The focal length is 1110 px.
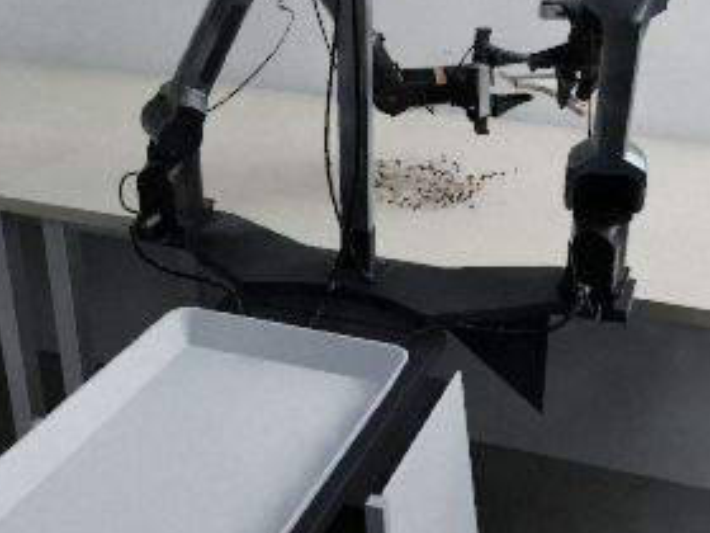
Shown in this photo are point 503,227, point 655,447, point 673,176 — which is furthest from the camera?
point 655,447

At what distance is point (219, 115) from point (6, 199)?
20.50 inches

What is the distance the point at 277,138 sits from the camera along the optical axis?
204.9cm

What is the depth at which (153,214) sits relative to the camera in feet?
5.102

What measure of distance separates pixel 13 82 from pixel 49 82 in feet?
0.236

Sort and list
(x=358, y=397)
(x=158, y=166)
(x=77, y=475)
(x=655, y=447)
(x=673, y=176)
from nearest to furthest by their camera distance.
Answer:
(x=77, y=475), (x=358, y=397), (x=158, y=166), (x=673, y=176), (x=655, y=447)

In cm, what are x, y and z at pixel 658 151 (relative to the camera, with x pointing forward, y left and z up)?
(199.0, -55.3, 21.1)

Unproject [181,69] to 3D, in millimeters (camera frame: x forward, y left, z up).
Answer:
(1525, 233, 265)

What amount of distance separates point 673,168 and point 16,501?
1.267 m

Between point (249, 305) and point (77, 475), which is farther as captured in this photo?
point (249, 305)

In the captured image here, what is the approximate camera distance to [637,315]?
150.2cm

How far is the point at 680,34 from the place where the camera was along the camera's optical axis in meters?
1.964

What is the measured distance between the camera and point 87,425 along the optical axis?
1.173 m

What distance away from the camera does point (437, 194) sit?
178.4 cm

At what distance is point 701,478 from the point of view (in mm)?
2294

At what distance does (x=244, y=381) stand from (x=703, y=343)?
1.232 meters

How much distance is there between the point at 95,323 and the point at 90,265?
0.158m

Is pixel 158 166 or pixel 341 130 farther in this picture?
pixel 158 166

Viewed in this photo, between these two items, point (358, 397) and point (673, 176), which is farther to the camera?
point (673, 176)

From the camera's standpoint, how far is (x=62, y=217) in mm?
1752

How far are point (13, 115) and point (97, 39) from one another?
14.15 inches

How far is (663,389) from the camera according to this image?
2249 mm

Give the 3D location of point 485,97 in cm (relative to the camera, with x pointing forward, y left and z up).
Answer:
(161.5, -19.1, 24.6)
